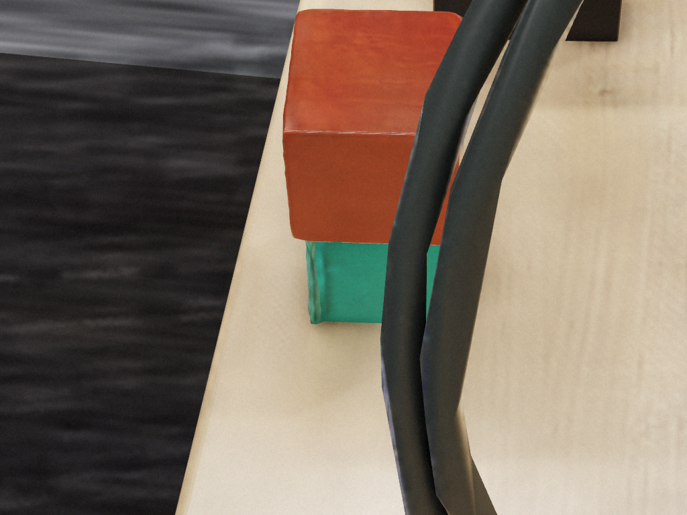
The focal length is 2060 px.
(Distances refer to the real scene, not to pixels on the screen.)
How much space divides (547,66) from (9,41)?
194.9 centimetres

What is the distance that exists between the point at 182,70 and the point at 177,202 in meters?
0.174

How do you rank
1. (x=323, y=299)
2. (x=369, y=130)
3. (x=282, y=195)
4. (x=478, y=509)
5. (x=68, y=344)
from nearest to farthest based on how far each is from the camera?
(x=478, y=509) < (x=369, y=130) < (x=323, y=299) < (x=282, y=195) < (x=68, y=344)

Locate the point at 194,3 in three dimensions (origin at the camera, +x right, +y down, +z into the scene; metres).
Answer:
(-0.155, -0.265, 2.150)

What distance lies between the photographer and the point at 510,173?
694 mm

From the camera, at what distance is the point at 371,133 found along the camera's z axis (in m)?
0.581

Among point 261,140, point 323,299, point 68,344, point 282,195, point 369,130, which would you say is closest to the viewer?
point 369,130

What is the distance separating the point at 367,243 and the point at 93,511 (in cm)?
119.3

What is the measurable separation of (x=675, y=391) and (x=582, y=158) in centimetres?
9.8

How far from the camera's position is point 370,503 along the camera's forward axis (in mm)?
616

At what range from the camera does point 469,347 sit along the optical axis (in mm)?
240

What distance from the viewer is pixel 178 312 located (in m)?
1.904

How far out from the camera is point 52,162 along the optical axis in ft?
6.628

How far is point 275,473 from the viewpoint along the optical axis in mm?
624

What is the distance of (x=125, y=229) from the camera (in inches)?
77.39

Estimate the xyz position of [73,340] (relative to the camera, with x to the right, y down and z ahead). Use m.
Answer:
(-0.247, 0.076, 1.887)

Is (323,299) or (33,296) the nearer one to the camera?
(323,299)

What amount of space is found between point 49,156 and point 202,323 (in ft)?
0.853

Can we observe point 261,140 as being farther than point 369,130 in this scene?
Yes

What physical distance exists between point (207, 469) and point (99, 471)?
3.916ft

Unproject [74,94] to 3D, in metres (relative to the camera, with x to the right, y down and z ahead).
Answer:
(-0.270, -0.164, 2.075)

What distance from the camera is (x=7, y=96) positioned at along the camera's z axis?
2.076m

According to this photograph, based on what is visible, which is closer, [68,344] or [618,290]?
[618,290]
